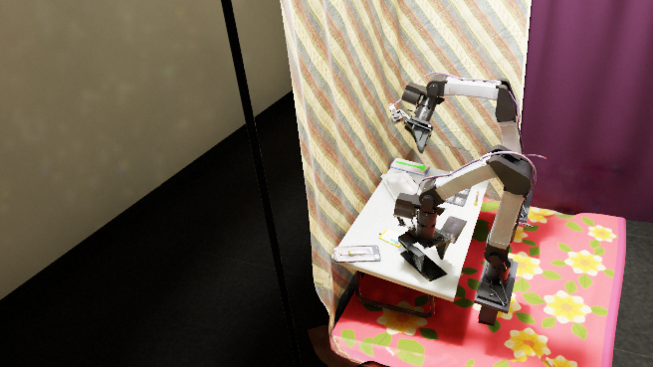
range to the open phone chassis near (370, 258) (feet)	5.3
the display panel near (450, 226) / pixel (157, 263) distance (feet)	4.0
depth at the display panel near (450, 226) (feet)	5.8
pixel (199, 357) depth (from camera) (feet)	5.4
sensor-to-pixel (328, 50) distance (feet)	4.8
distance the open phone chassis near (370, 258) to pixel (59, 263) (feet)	4.3
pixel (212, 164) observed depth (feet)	9.4
